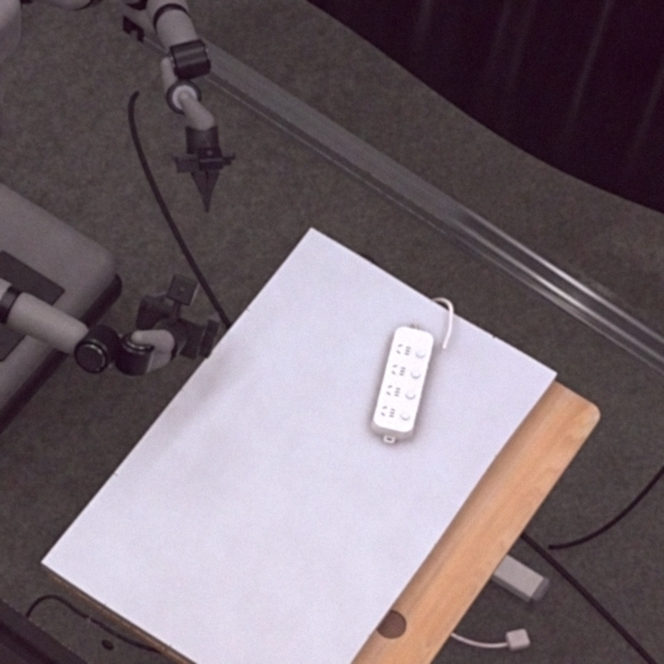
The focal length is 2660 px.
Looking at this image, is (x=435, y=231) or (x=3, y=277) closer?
(x=3, y=277)

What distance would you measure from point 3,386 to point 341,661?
1046 mm

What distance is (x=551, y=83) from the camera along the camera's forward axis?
5321mm

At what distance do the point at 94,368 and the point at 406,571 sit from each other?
604 mm

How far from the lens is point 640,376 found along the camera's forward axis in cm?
532.7

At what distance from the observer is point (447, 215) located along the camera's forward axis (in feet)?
17.744

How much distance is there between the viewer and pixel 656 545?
513.2 cm

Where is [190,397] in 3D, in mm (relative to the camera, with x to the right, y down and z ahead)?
(-237, 109, 4452)

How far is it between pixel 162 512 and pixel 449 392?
53.9 centimetres

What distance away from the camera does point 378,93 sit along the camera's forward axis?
18.455 ft

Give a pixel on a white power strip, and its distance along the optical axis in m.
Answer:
[411,369], 4.486 m

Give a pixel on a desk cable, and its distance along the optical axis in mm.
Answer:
(104, 628), 4248 mm

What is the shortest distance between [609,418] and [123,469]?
4.168ft

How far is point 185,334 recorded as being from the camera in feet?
14.260

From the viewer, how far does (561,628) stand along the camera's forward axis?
501.9 cm

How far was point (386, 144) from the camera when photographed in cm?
555.8

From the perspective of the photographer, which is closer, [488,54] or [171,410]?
[171,410]

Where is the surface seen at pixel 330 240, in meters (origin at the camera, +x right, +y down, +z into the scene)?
(-0.002, -0.159, 4.639)

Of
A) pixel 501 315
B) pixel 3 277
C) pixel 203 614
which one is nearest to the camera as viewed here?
pixel 203 614
